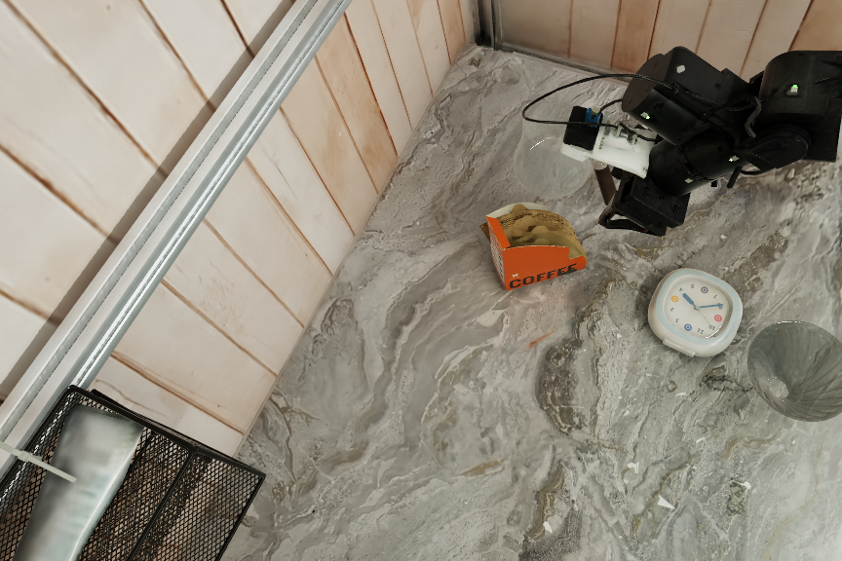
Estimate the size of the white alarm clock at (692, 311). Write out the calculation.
Real span ≈ 10.4 cm
Edges: (653, 292), (735, 333)
Span in pixels = √((735 − 653)² + (333 − 292)²) = 92 px
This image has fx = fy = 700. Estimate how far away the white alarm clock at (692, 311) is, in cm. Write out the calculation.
Depth = focal length × real span ÷ span in pixels = 700 × 10.4 ÷ 92 = 79.1 cm
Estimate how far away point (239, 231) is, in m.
0.713
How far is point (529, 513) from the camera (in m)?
0.774
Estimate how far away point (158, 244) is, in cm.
53.0
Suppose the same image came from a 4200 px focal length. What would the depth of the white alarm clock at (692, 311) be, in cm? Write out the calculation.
Depth = focal length × real span ÷ span in pixels = 4200 × 10.4 ÷ 92 = 474.8 cm
